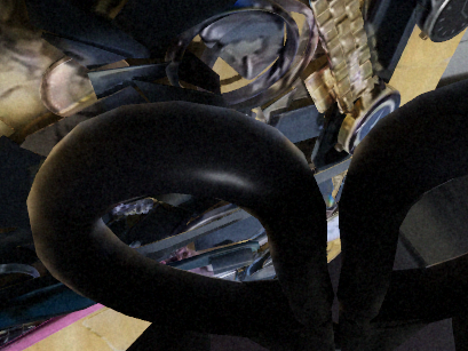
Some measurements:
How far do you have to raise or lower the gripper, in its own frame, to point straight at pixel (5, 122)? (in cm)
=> 1.4 down
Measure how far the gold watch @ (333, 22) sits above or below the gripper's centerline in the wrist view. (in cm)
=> 0.9 up
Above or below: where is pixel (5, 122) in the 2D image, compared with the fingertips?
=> above
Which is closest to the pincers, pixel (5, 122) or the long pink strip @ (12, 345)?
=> pixel (5, 122)
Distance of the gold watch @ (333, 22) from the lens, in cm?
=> 22.1
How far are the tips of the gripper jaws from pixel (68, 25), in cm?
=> 12.0
